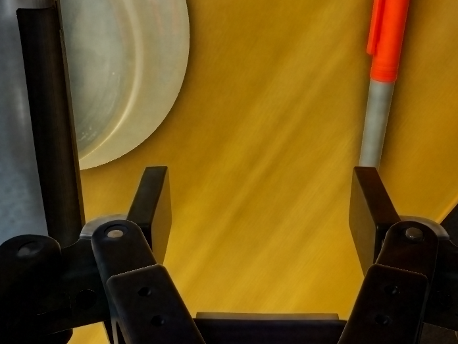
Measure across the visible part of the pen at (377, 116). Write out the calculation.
Actual size ~ 1.1 cm
Opposite edges: (365, 115), (388, 118)
Apparent size = sqrt((388 - 365)**2 + (118 - 115)**2) = 23 px
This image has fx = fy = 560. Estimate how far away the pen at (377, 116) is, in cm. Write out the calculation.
Depth = focal length * actual size / apparent size = 560 * 1.1 / 23 = 26.8 cm
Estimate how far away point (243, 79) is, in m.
0.27
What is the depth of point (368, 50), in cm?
25.8
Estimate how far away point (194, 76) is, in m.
0.27
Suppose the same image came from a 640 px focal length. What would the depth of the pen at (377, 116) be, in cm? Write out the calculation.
Depth = focal length * actual size / apparent size = 640 * 1.1 / 23 = 30.6 cm
